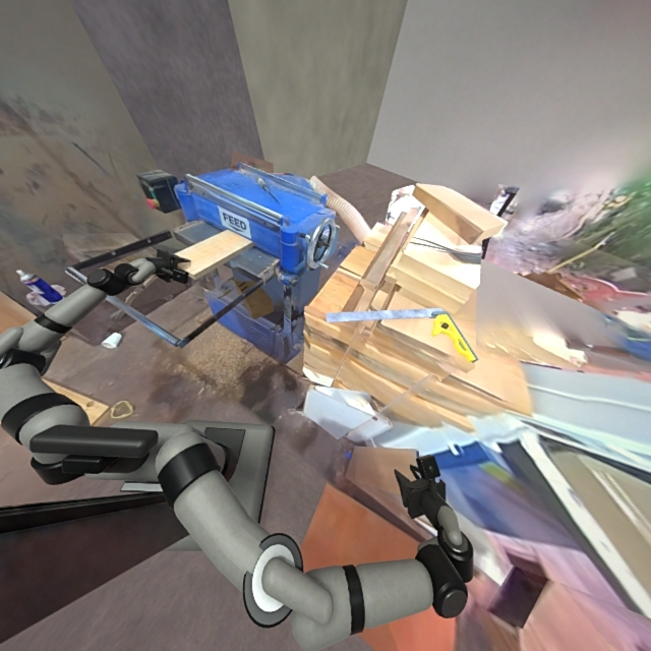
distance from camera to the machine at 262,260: 91.9 centimetres
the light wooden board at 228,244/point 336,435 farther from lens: Point 336,435
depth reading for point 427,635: 85.0 centimetres
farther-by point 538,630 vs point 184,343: 15.8 centimetres
